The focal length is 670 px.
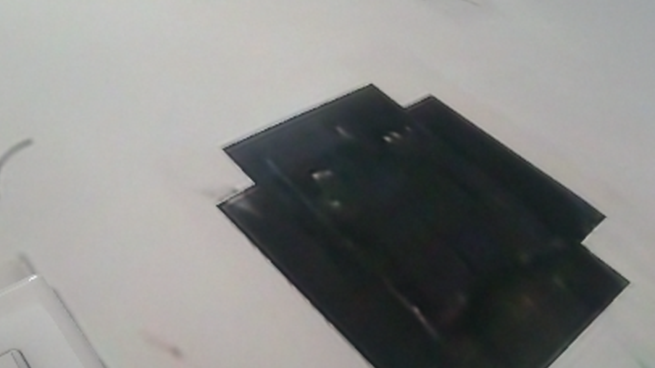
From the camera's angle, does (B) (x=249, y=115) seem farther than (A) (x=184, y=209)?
Yes

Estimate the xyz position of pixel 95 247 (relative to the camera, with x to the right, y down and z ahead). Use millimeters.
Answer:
(-85, 23, 241)

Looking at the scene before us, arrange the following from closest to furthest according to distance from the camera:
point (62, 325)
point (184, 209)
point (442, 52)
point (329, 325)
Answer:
1. point (62, 325)
2. point (329, 325)
3. point (184, 209)
4. point (442, 52)

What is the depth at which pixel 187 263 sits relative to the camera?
0.246m

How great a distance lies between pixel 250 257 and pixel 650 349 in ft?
0.498

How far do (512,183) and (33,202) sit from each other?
0.210 metres

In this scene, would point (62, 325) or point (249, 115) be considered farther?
point (249, 115)

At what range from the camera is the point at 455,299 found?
263mm

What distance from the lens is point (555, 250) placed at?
29.4 cm

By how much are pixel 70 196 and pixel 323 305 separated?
107 mm

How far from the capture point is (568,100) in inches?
15.10

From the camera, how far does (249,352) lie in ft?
0.743

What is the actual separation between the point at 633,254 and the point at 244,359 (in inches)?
7.00

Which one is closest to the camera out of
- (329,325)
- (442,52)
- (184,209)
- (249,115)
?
(329,325)

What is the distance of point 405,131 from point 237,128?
0.083m

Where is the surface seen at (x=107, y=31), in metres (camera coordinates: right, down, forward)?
(-0.117, -0.081, 0.339)

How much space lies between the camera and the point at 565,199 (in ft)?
1.050

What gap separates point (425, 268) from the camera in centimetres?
27.0

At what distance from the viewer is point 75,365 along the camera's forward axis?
0.179 m

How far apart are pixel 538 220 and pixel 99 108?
0.201 metres

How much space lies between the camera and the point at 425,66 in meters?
0.379

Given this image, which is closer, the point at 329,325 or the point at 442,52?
the point at 329,325

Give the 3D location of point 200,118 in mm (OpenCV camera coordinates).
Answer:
(-59, -30, 306)
